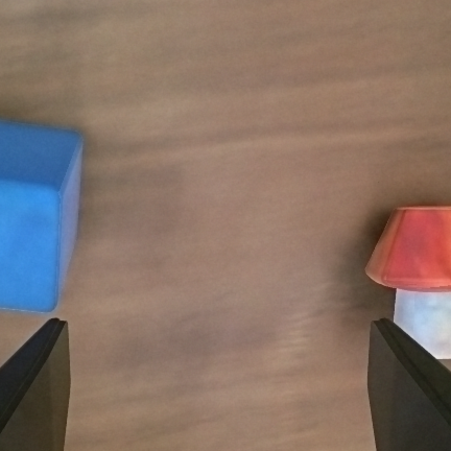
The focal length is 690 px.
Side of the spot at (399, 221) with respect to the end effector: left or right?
The spot at (399, 221) lies to the gripper's right.
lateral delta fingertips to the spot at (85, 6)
In the left-right direction, the spot at (85, 6) is displaced from the claw by 26 mm to the left.
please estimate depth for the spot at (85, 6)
The spot at (85, 6) is at a depth of 140 mm.
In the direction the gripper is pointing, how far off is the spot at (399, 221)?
Moving straight along its axis, the tool tip reaches the level of the spot at (399, 221) after 45 mm.
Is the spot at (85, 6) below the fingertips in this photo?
No.
